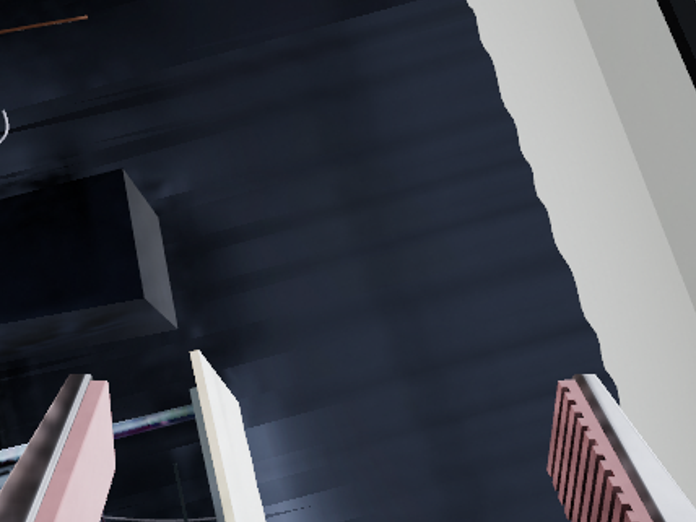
Pixel (221, 20) sits one hundred eighty-nine centimetres from the camera.
Measured from the camera, the farther of pixel (88, 254) and pixel (633, 496) is pixel (88, 254).
The Euclidean distance from pixel (93, 270) to pixel (221, 20) measures sixty-three centimetres.
From pixel (39, 78) to pixel (594, 506) it is one hundred ninety centimetres.
The depth of pixel (594, 506) is fifteen centimetres.
